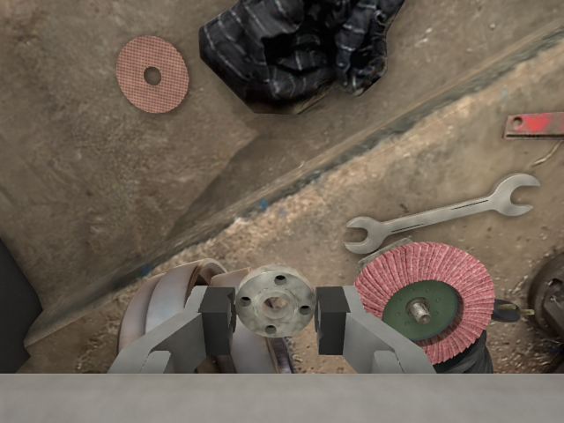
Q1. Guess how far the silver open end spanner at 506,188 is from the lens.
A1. 26.8cm

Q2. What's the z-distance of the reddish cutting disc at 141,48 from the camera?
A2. 27.3cm

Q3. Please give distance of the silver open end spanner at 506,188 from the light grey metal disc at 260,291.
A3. 25.5cm

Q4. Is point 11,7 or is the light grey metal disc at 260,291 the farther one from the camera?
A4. point 11,7

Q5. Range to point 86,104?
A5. 29.1cm

